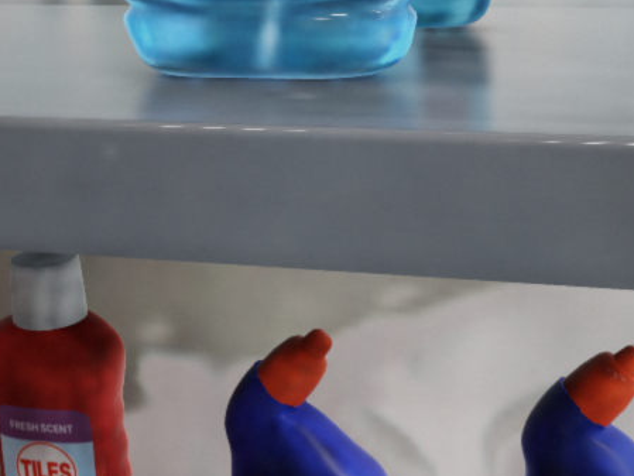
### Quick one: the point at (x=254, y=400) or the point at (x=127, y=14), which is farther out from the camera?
The point at (x=254, y=400).

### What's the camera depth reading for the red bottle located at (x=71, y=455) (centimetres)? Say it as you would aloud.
Fifty-three centimetres.

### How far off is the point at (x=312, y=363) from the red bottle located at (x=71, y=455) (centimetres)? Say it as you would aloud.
Fifteen centimetres.

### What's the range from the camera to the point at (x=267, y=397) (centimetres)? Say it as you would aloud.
Forty-nine centimetres.

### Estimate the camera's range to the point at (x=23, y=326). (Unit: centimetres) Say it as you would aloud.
Fifty-one centimetres.

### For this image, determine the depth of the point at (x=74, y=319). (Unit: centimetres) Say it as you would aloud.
Fifty-two centimetres.

